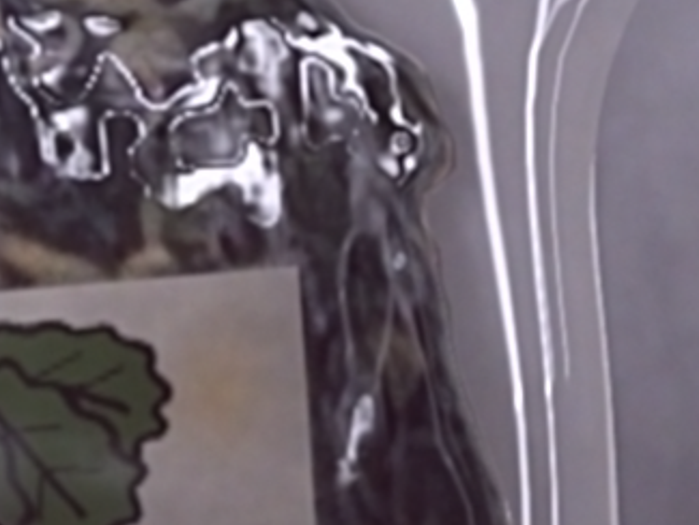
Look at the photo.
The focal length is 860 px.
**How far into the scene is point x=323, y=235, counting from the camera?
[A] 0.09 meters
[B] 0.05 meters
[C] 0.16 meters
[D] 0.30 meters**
A

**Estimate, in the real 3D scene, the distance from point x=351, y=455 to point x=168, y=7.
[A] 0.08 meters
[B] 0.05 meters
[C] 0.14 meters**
B

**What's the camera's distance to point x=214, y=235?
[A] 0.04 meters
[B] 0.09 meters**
B

